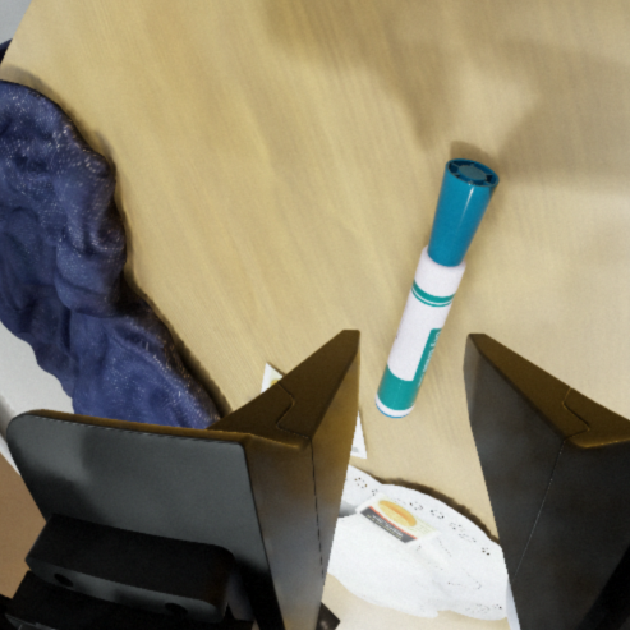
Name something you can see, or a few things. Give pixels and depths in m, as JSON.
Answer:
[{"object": "marker", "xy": [426, 308], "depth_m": 0.174}, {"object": "navy blue cloth", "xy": [51, 281], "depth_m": 0.402}, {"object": "white paper doily", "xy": [472, 552], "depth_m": 0.306}, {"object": "tea bag packet", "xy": [384, 516], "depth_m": 0.340}]

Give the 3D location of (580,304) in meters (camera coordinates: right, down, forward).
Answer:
(0.094, -0.003, 0.151)

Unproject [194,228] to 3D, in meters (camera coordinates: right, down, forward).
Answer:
(-0.071, -0.050, 0.270)

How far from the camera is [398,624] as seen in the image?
0.576 meters

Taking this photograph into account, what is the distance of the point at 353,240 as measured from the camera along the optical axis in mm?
201

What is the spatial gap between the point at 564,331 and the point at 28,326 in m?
0.529

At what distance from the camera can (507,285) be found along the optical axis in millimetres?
166

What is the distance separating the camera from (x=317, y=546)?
7.0cm

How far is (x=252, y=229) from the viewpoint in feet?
0.782

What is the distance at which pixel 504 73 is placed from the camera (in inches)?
4.81

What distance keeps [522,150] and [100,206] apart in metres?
0.257

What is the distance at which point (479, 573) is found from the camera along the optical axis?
1.058ft

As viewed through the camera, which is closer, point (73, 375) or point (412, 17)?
point (412, 17)

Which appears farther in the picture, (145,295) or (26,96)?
(145,295)

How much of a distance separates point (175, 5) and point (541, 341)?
0.217 meters

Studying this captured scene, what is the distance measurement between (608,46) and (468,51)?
0.043m

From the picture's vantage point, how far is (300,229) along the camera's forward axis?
21.7cm

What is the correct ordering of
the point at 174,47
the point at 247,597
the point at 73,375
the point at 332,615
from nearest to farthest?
the point at 247,597 < the point at 174,47 < the point at 73,375 < the point at 332,615
